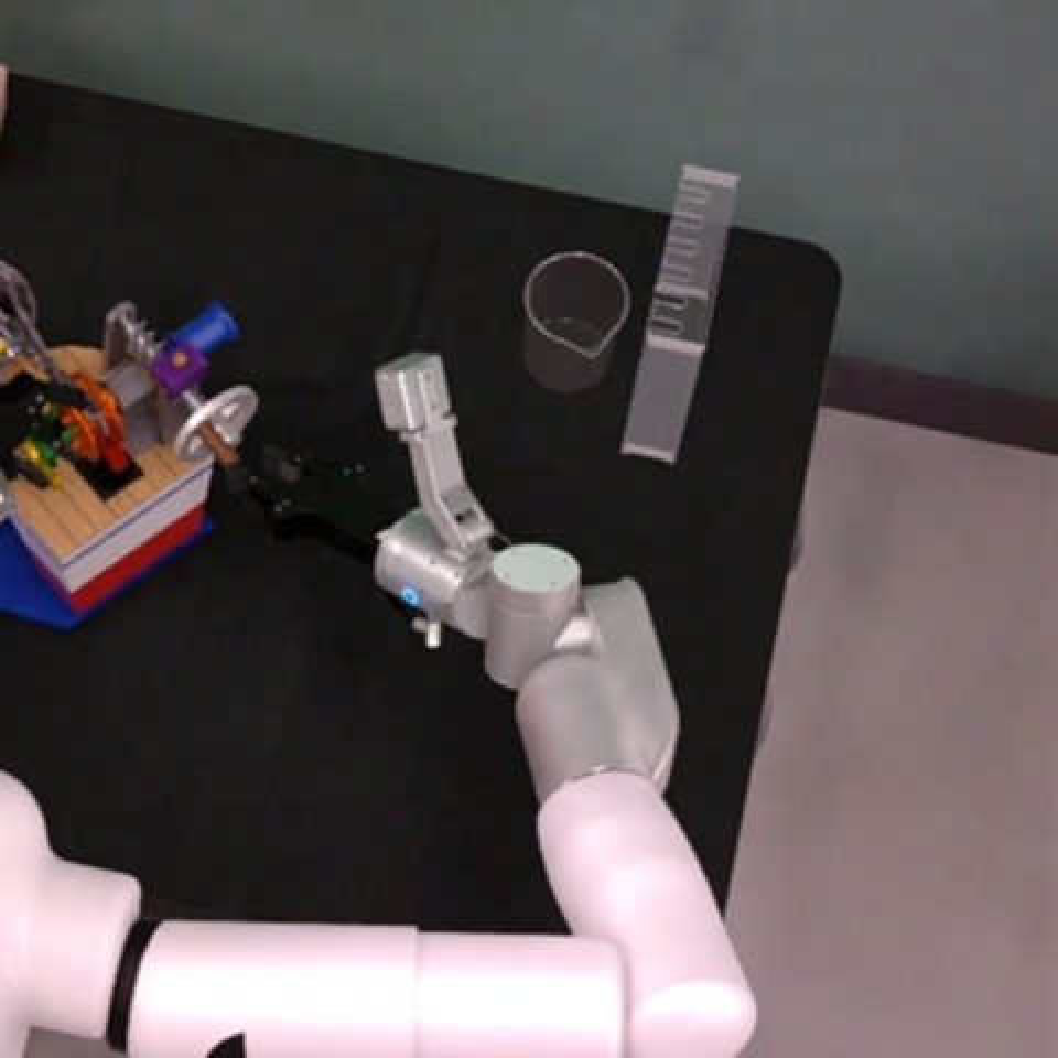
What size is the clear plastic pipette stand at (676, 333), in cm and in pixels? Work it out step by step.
Physical size ≈ 22.9 cm
Endpoints: (651, 456), (710, 170)
Size in the image = √((710 − 651)² + (456 − 170)²) = 292 px
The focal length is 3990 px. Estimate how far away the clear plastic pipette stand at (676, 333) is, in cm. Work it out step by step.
Distance from the camera = focal length × physical size ÷ size in the image = 3990 × 22.9 ÷ 292 = 312.9 cm
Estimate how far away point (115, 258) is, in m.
3.12
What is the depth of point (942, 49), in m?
3.37
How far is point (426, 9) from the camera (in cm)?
348.6
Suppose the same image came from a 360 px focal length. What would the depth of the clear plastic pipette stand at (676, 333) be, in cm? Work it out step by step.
Distance from the camera = focal length × physical size ÷ size in the image = 360 × 22.9 ÷ 292 = 28.2 cm
